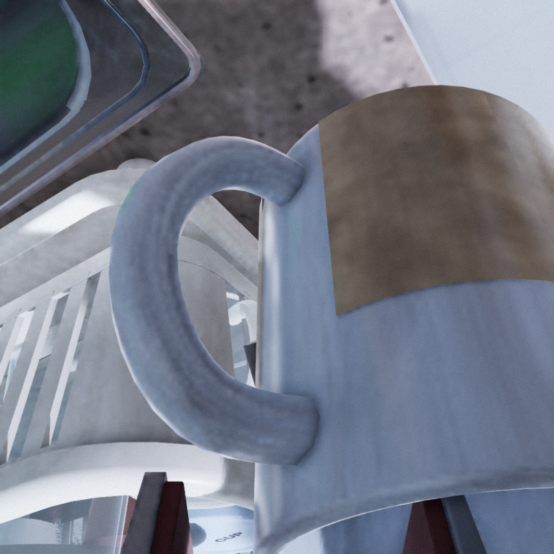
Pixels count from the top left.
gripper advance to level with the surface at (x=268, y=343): 1 inch.
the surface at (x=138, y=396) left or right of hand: Left.
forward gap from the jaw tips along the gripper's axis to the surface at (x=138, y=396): 3 inches.
